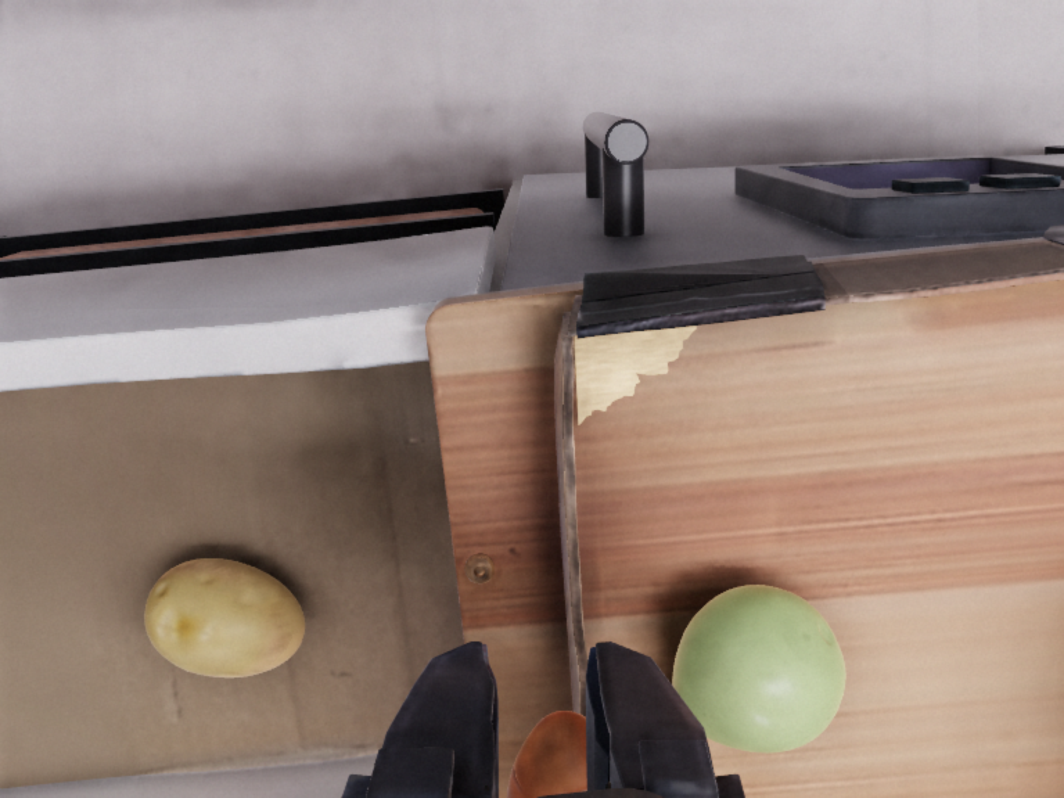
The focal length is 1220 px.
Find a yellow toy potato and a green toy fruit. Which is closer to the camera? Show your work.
Yellow toy potato: at (236, 600), depth ≈ 35.0 cm
Green toy fruit: at (776, 692), depth ≈ 24.3 cm
Comparison: 24.3 < 35.0
Closer to the camera: green toy fruit
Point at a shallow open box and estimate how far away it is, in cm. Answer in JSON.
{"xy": [679, 301], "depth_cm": 24.4}
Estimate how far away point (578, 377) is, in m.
0.263
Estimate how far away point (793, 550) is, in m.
0.273
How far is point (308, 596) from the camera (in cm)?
38.1
